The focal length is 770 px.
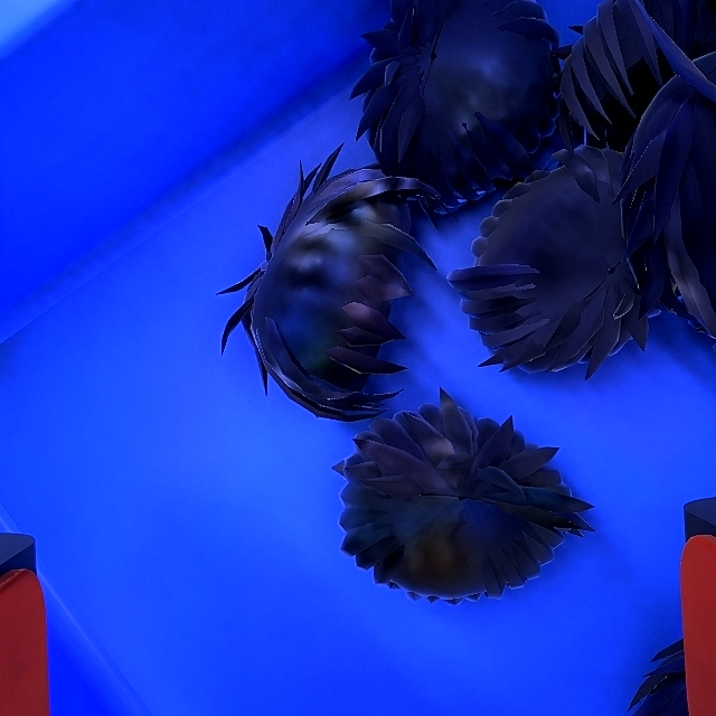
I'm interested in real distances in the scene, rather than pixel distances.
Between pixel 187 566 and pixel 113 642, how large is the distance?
0.034 meters

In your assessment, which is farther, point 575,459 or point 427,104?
point 575,459

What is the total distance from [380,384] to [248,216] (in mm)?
60

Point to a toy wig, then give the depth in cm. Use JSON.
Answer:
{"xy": [397, 468], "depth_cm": 17.6}

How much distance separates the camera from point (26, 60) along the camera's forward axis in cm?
13.3

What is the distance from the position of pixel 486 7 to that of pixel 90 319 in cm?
13.6

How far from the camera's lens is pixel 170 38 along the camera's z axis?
0.151 m

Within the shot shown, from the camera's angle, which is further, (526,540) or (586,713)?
(586,713)

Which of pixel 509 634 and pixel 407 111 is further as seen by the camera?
pixel 509 634

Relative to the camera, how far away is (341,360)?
179 millimetres

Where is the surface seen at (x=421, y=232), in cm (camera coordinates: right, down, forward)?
(1.7, -3.5, 21.1)

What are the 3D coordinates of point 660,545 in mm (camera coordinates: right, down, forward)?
(83, 51, 210)

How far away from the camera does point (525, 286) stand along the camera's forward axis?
173mm

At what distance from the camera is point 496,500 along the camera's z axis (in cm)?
17.2

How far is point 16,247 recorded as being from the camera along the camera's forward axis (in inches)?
7.56

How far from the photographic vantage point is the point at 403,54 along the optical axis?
0.170 meters

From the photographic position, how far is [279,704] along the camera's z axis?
22.6 cm

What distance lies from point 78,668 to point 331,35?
0.190 meters
